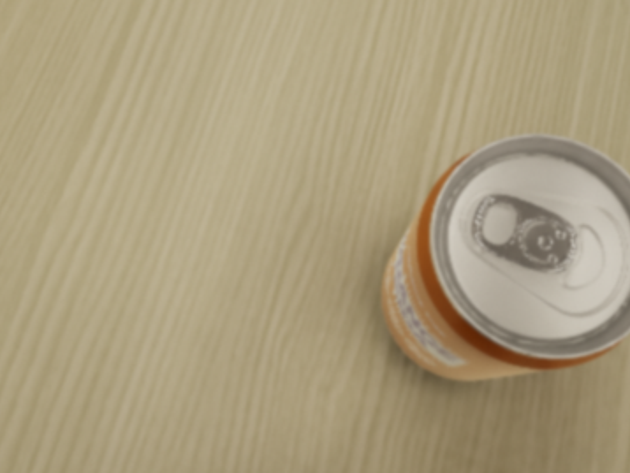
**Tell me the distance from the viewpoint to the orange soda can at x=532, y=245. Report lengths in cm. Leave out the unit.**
18

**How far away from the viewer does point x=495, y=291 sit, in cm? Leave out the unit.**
18

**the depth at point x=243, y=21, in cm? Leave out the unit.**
30

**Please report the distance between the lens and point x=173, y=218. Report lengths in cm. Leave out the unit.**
28

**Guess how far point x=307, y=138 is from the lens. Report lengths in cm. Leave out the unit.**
29

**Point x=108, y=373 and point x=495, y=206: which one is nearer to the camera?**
point x=495, y=206

